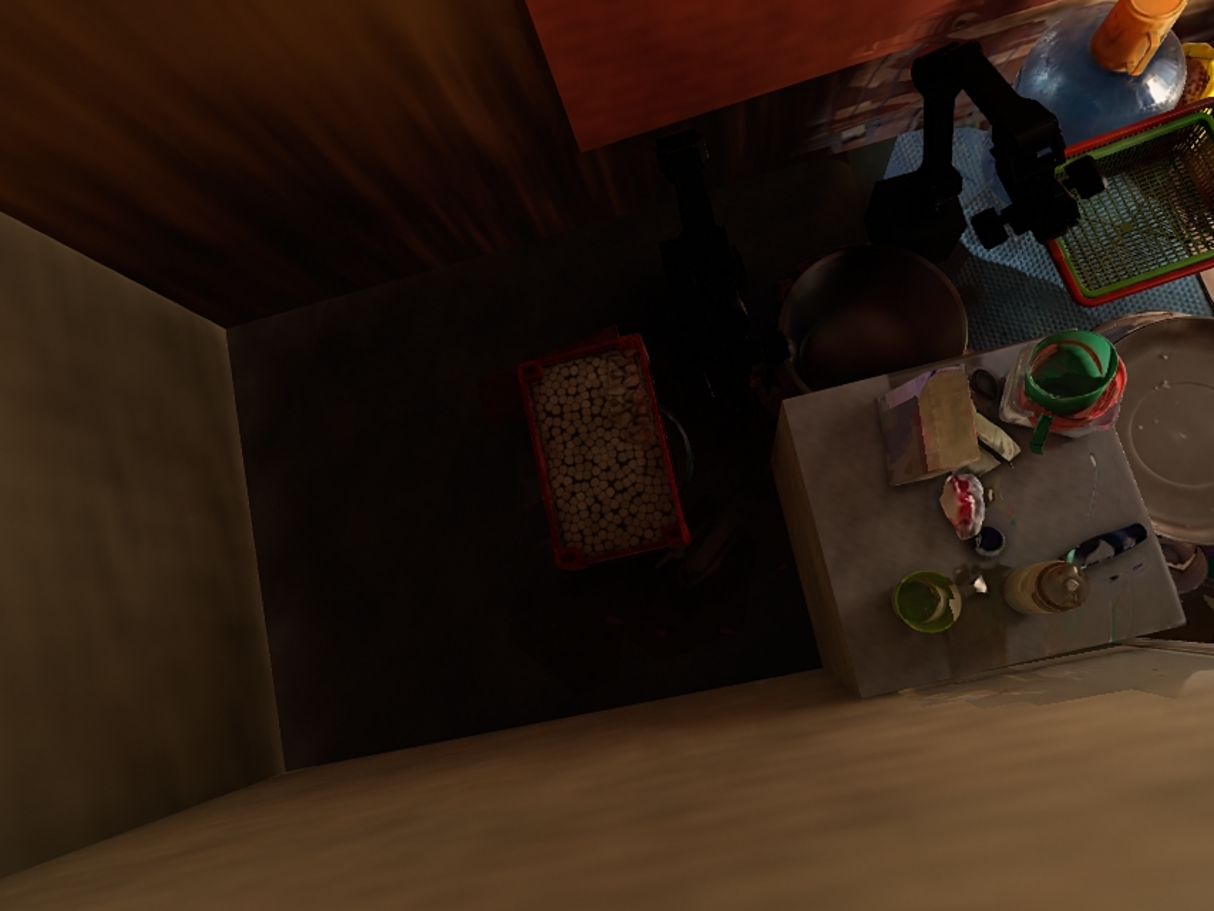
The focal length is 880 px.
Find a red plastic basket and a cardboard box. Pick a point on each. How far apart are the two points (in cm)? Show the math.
Red plastic basket: at (1056, 255), depth ≈ 139.6 cm
Cardboard box: at (934, 437), depth ≈ 116.7 cm
Gap in the image plane ≈ 41.3 cm
Depth gap = 139.6 - 116.7 = 22.9 cm
Straight-line distance = sqrt(gap in the image plane^2 + depth gap^2) = sqrt(41.3^2 + 22.9^2) = 47.2 cm
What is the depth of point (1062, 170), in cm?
145.0
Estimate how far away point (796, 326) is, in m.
1.877
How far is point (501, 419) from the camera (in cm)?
192.1
